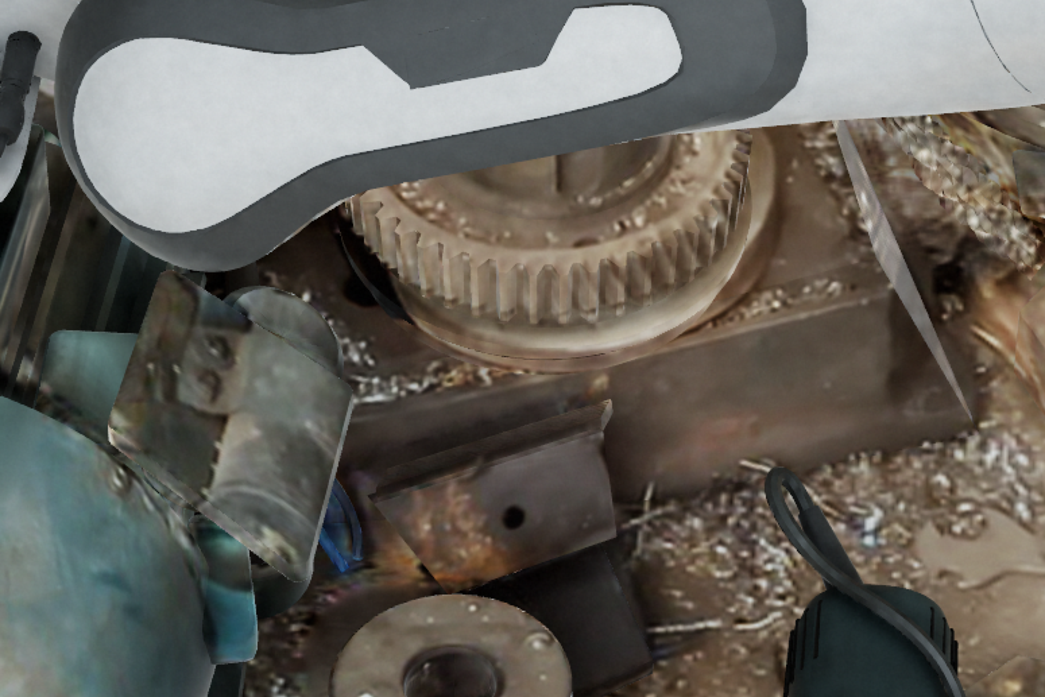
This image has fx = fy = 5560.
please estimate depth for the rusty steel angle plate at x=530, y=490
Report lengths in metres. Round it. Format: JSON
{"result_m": 2.1}
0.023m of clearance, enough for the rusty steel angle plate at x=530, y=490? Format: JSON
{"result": false}
